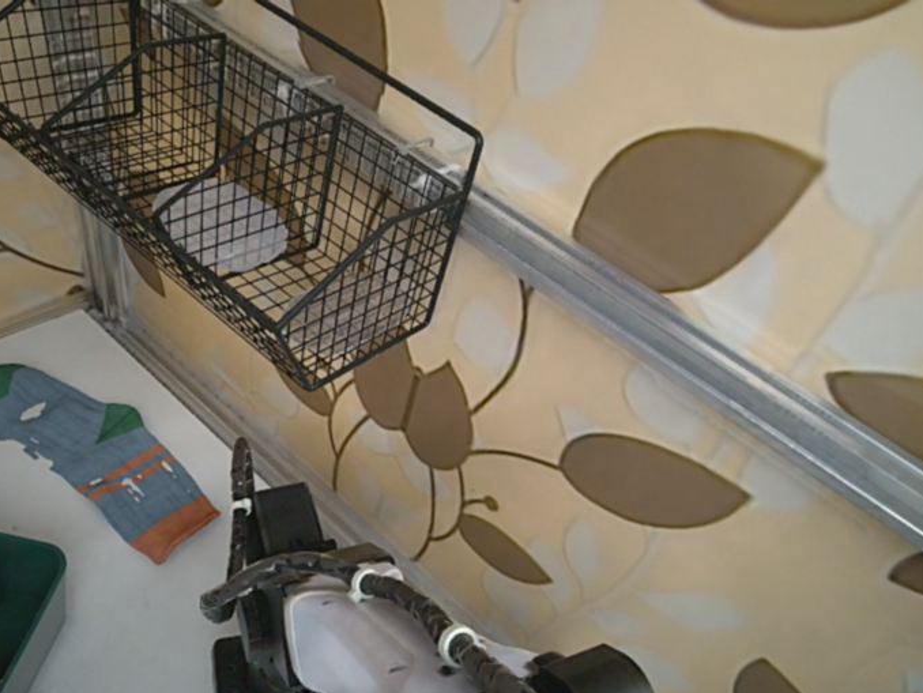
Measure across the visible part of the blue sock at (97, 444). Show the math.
True span: about 10.6 cm
Opposite edges: (69, 483), (127, 404)
Span in pixels = sqrt((127 - 69)^2 + (483 - 404)^2) = 98 px
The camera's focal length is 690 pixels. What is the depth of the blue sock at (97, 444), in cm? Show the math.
Distance = focal length * true span / span in pixels = 690 * 10.6 / 98 = 74.6 cm
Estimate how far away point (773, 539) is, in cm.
47.3
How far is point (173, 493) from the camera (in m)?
0.719
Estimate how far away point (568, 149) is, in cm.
43.2
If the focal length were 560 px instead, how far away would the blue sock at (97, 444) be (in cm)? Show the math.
Distance = focal length * true span / span in pixels = 560 * 10.6 / 98 = 60.6 cm
